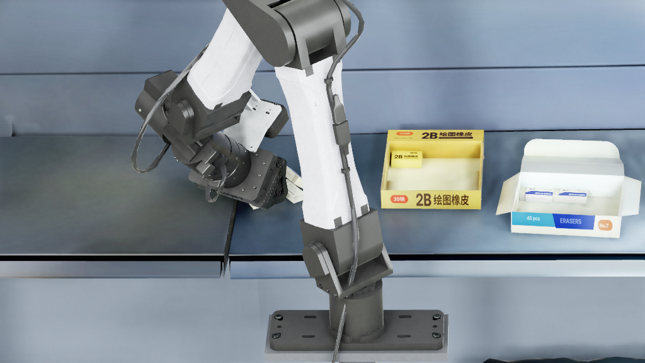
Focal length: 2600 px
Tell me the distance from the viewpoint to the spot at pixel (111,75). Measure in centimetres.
In camera coordinates, the spot at pixel (111,75) has a depth of 341 centimetres.
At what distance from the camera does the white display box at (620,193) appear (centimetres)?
The depth of the white display box at (620,193) is 326 centimetres.
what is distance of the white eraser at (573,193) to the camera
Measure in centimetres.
The range from the camera to the white eraser at (573,193) is 326 centimetres.
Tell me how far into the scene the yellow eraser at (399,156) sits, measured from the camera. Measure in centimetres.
The yellow eraser at (399,156) has a depth from the camera of 335 centimetres.
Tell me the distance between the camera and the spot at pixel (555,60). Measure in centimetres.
From the viewpoint of this photo, the spot at pixel (555,60) is 337 centimetres away.
